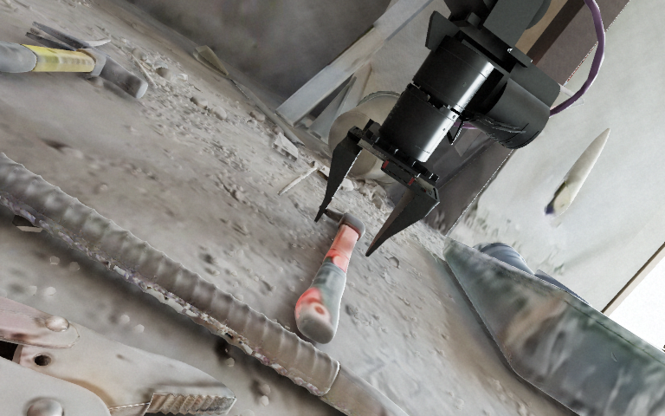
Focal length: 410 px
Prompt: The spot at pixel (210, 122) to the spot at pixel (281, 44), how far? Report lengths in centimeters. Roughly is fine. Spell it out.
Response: One hundred twenty-two centimetres

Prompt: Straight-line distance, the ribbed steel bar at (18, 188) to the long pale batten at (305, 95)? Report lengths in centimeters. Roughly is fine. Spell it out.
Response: Ninety-three centimetres

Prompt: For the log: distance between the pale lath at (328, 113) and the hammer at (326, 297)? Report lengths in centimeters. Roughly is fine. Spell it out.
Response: Ninety-three centimetres

